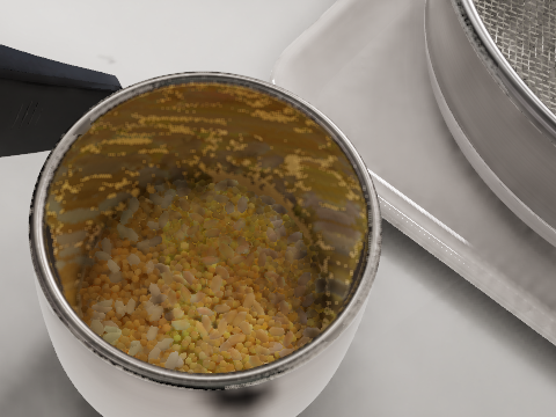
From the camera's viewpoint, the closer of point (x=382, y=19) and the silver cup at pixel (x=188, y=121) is the silver cup at pixel (x=188, y=121).
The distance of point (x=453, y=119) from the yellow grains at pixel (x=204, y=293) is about 108 mm.
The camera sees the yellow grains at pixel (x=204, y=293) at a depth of 164 mm.
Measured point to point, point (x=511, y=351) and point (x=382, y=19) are 130 mm apart.
